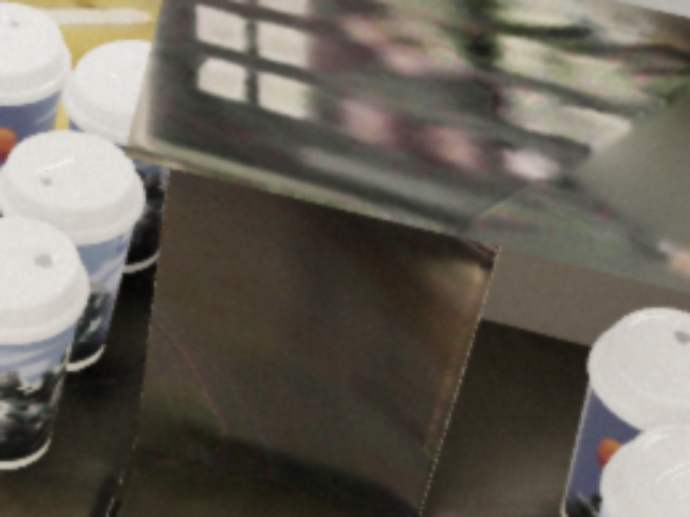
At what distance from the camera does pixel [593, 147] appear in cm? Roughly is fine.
82
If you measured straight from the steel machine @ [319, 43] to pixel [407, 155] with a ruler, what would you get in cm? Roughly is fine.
7
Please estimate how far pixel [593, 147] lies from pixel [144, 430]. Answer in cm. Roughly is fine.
40
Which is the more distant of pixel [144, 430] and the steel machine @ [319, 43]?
pixel [144, 430]
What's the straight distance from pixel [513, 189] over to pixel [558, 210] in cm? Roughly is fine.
2
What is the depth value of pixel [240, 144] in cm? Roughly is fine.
82
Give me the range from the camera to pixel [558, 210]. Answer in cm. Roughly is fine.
82
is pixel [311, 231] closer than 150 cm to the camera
Yep
